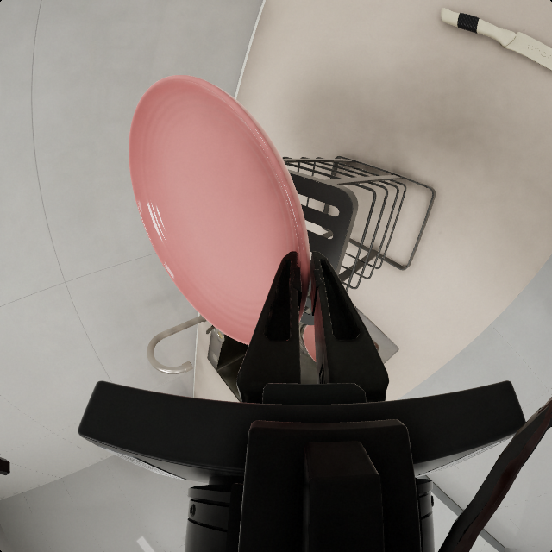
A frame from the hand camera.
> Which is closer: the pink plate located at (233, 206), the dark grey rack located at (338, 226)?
The pink plate
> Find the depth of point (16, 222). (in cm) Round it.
32 cm
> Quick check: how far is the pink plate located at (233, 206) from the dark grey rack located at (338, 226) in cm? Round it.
7 cm
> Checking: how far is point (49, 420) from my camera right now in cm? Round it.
68 cm
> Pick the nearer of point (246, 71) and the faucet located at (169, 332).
Point (246, 71)
